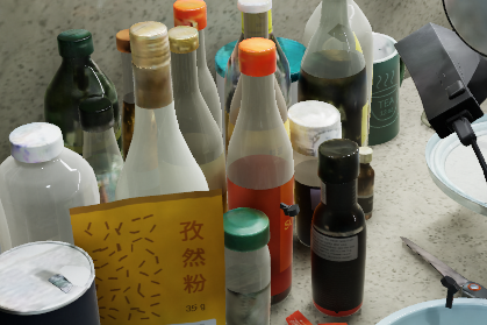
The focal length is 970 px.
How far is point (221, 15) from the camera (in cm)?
103.4
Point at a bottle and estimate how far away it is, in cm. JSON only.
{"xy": [259, 13], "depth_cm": 83.3}
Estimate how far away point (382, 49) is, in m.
1.14
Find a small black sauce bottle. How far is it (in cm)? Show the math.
Position in the image: (342, 280)
Endpoints: (310, 247), (365, 247)
Span in the image = 365 − 310 = 55 px
Physical span ≈ 4.7 cm
Depth = focal length × physical span / span in the image = 970 × 4.7 / 55 = 82.9 cm
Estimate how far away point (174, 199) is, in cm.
74.5
